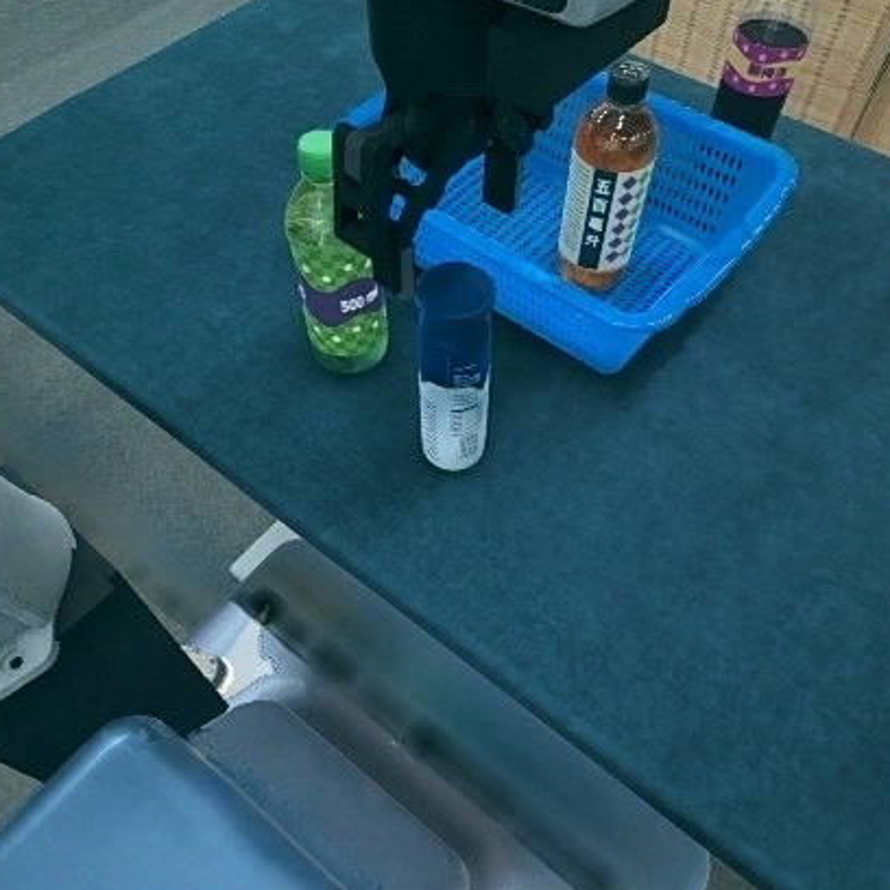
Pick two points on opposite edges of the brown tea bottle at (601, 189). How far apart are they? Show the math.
Physical size ≈ 6.2 cm
Edge pixels: (567, 183), (643, 198)
Size in pixels = √((643 - 567)² + (198 - 183)²) = 77 px
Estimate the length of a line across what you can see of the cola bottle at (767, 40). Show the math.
Physical size ≈ 6.3 cm
Edge pixels: (735, 27), (804, 55)
Size in pixels = √((804 - 735)² + (55 - 27)²) = 74 px
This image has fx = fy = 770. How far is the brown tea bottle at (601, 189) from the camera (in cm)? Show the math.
Distance = focal length · physical size / size in pixels = 770 · 6.2 / 77 = 62.0 cm
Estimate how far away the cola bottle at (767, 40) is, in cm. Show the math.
Distance = focal length · physical size / size in pixels = 770 · 6.3 / 74 = 65.6 cm
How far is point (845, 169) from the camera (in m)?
0.816
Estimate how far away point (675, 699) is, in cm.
49.5
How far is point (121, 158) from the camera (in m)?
0.806
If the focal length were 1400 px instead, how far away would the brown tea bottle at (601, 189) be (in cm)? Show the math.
Distance = focal length · physical size / size in pixels = 1400 · 6.2 / 77 = 112.7 cm
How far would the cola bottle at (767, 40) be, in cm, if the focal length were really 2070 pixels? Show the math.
Distance = focal length · physical size / size in pixels = 2070 · 6.3 / 74 = 176.2 cm
